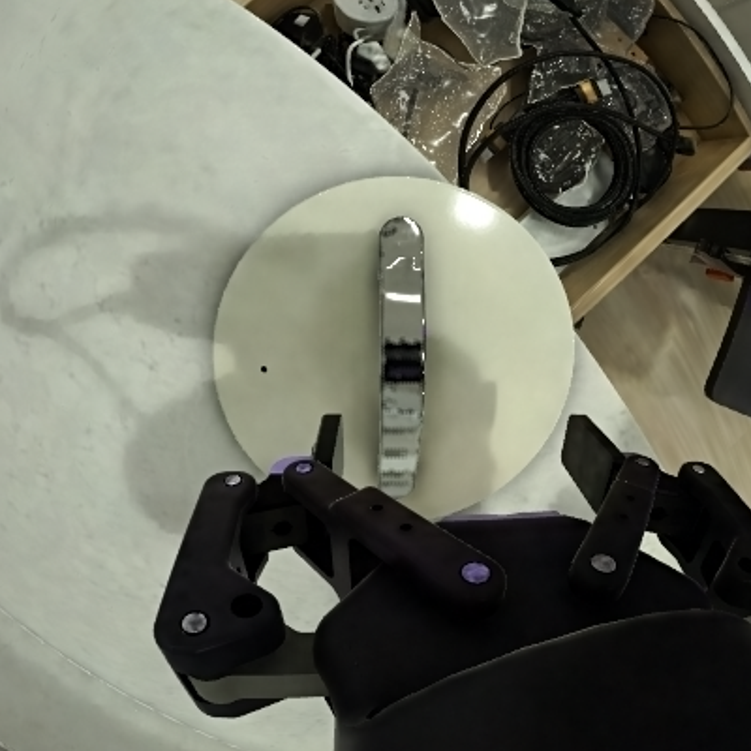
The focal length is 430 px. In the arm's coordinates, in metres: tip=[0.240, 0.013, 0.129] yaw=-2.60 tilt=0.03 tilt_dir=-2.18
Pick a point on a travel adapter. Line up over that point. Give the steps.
Travel adapter: pixel (367, 4)
Spot straight below the gripper: (431, 365)
Offset right in the image: about -0.039 m
Offset up in the image: about 0.294 m
Image right, in the arm's axes = (cos(yaw), sin(yaw)) = (cos(-2.60), sin(-2.60)) = (-0.857, -0.516)
Image up, in the arm's axes = (-sin(yaw), cos(yaw)) = (0.516, -0.857)
Move = offset right * image right + offset up * image up = -0.039 * (-0.857, -0.516) + 0.294 * (0.516, -0.857) = (0.185, -0.232) m
New position = tip + move = (0.240, 0.013) + (0.185, -0.232) = (0.425, -0.219) m
Length of the move = sqrt(0.185^2 + (-0.232)^2) = 0.297 m
Lined up before moving (within 0.02 m)? 0.297 >= 0.02, so no
